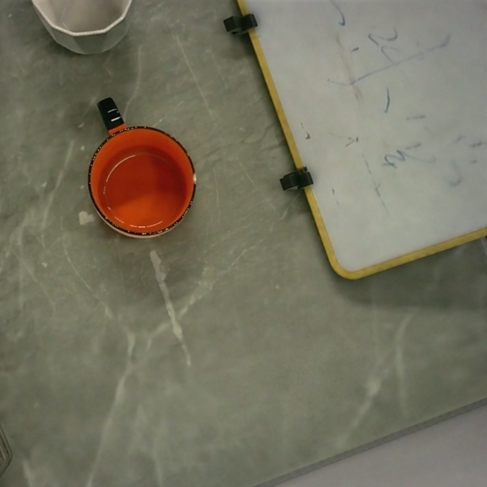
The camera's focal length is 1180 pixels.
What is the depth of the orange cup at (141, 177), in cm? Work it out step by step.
Physical size ≈ 9.1 cm
Edge pixels: (135, 237), (148, 126)
Size in the image = √((148 - 135)² + (237 - 126)²) = 112 px
Depth = focal length × physical size / size in the image = 1180 × 9.1 / 112 = 95.9 cm
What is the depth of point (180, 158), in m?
1.007
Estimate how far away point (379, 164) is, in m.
0.997
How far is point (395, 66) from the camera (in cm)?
98.0
